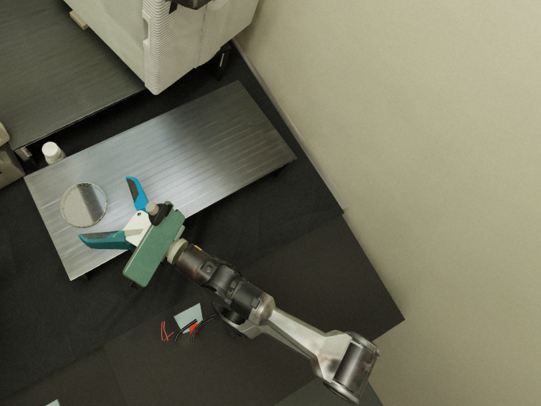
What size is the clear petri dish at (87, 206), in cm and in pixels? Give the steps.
Physical size ≈ 10.2 cm
Edge pixels: (60, 205), (107, 205)
Size in pixels = 107 - 60 = 47 px
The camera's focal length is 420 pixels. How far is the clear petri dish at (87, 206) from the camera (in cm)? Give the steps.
Depth = focal length × physical size / size in pixels = 420 × 10.2 / 47 = 91.1 cm
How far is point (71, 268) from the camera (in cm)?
90.7
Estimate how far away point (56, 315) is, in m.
1.008
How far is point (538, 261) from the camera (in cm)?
71.8
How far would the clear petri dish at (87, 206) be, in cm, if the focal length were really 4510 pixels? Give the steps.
Depth = focal length × physical size / size in pixels = 4510 × 10.2 / 47 = 978.8 cm
